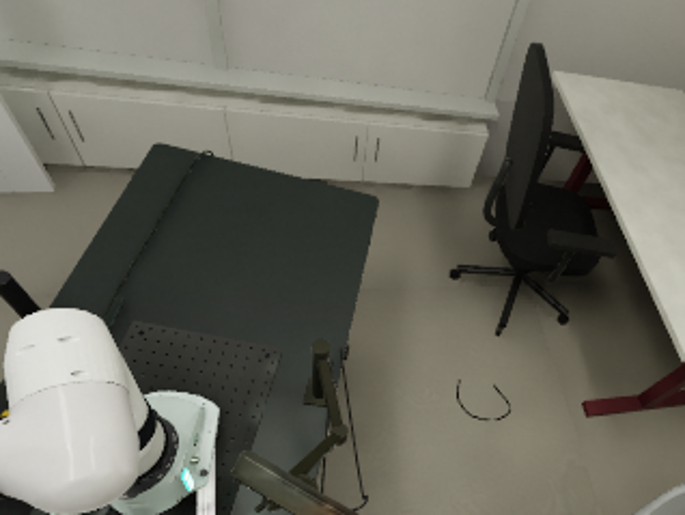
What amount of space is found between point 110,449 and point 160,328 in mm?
567

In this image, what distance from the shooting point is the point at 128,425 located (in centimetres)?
62.0

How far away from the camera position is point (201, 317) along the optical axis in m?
1.171

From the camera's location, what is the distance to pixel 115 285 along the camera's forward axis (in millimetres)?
1215

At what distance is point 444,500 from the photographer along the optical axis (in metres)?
1.663

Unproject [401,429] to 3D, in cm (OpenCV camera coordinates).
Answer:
(24.6, 70.6, 184.1)

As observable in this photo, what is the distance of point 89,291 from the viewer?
120.2 centimetres

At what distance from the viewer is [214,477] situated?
3.058 feet

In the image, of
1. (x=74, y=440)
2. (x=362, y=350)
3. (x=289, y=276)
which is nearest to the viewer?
(x=74, y=440)

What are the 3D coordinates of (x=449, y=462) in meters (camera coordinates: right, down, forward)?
(0.425, 0.825, 1.756)

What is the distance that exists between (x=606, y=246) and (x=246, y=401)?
1.326 metres

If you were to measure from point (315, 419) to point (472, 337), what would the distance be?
1.288 meters

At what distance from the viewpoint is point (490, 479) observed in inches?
67.33

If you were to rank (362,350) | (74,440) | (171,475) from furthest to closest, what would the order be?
(362,350) → (171,475) → (74,440)

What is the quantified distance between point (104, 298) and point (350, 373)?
3.400 feet

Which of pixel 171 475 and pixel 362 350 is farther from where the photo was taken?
pixel 362 350

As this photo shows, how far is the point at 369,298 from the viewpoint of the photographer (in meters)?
2.234

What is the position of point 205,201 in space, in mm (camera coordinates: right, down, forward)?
(-314, -118, 1388)

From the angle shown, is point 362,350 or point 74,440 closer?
point 74,440

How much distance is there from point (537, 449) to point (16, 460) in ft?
5.815

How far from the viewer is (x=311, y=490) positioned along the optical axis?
0.603 m

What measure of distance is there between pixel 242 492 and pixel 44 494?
1.444ft
